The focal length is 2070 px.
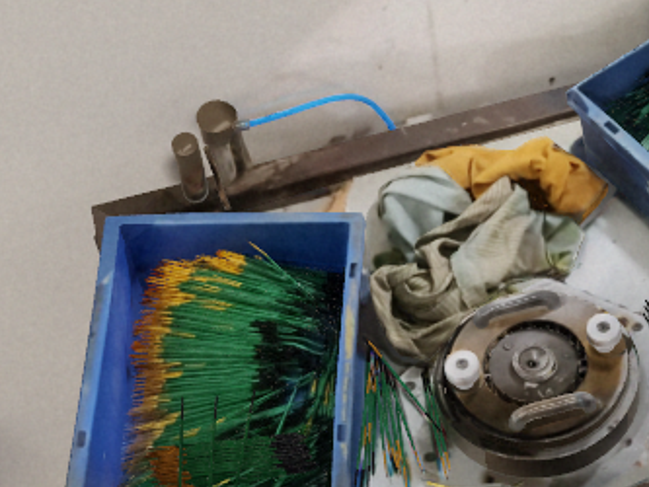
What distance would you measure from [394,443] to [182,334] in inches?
11.52

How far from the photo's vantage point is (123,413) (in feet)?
8.304

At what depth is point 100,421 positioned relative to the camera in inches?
95.44

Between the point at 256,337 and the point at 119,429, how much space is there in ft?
0.648

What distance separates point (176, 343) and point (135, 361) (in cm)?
5.6

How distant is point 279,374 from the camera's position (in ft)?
8.323

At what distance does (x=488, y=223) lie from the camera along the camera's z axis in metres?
2.584

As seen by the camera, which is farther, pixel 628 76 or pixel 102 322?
pixel 628 76

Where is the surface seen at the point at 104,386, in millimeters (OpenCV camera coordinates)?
(-259, 168, 2450)

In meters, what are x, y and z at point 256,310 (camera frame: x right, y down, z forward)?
(-0.083, 0.082, 2.546)

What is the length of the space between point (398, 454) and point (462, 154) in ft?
1.392

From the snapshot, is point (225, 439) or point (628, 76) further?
point (628, 76)

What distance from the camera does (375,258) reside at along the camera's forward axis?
2641mm

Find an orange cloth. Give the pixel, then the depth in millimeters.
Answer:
(572, 176), 2605 millimeters

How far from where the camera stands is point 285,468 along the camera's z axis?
2.442 meters

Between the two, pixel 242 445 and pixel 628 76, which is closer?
pixel 242 445

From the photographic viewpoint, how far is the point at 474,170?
2.621 m

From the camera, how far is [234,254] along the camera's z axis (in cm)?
258.6

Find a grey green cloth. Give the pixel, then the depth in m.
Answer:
(486,244), 2.567 m
